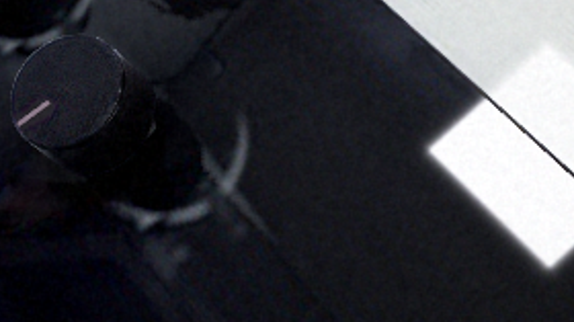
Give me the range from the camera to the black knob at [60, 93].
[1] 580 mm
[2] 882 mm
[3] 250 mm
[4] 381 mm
[3]
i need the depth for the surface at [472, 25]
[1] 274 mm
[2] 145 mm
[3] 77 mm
[1]
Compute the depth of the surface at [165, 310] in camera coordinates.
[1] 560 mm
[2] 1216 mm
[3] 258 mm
[3]
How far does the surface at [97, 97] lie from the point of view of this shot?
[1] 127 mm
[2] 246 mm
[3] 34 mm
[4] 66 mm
[2]
